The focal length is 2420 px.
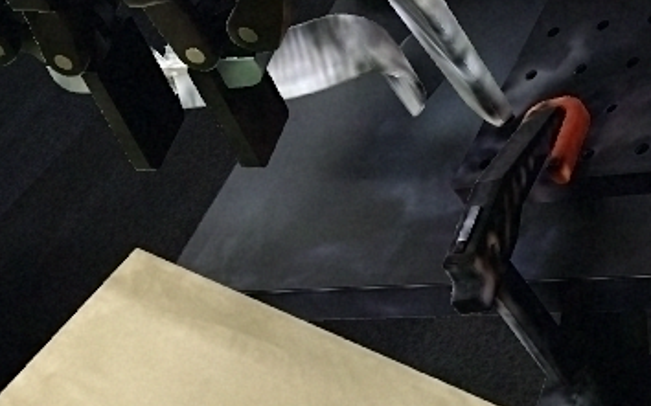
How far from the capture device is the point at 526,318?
918 mm

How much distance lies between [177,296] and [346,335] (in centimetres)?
147.5

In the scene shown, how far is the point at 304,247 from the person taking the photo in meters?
1.033

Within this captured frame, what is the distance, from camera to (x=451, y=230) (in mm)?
982

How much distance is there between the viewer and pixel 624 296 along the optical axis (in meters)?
0.909

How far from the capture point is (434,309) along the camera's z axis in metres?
0.975

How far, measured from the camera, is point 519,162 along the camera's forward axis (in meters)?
0.922

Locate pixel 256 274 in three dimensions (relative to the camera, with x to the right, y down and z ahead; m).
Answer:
(-0.030, 0.031, 1.038)

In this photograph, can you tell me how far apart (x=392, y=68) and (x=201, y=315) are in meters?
0.132

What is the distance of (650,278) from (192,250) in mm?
259

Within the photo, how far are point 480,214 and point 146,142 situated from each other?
0.281 metres

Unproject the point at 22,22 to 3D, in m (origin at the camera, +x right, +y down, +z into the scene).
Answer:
(-0.078, -0.047, 0.624)

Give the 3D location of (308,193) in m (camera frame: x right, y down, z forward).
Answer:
(-0.008, -0.004, 1.061)

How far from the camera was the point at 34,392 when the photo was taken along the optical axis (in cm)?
101.9

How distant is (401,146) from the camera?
1.046m

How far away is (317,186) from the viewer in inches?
41.77

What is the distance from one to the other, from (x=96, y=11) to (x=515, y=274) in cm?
32.7

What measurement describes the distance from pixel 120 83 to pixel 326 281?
0.382 m
